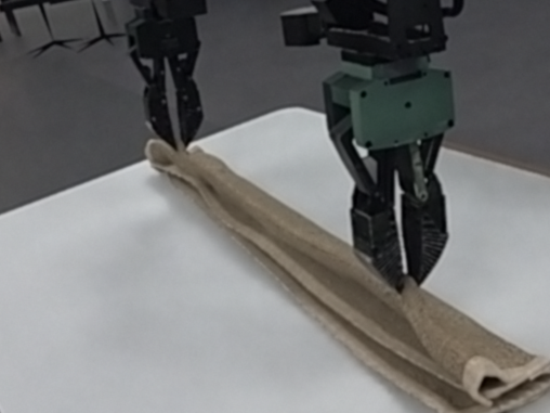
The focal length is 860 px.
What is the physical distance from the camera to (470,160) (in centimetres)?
103.9

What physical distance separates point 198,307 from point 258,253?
101mm

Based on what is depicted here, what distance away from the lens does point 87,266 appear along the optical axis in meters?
1.026

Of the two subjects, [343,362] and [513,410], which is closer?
[513,410]

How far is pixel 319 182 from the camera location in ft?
3.585

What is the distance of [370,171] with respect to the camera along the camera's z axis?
615mm

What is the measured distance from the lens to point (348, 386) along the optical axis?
0.682 m

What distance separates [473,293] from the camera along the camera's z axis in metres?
0.759

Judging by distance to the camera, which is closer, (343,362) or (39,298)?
(343,362)

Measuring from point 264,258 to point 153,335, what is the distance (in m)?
0.147

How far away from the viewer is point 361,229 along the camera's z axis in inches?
24.84

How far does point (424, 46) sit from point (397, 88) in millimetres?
38

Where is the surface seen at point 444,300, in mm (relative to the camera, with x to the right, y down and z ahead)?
(150, 83, 760)

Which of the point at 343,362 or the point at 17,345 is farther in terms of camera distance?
the point at 17,345

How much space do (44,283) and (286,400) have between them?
1.395 ft

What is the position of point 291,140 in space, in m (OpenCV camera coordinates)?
(0.025, -0.098, 1.276)

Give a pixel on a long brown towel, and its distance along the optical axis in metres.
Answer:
(473, 384), 0.582 metres

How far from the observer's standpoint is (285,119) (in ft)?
4.532
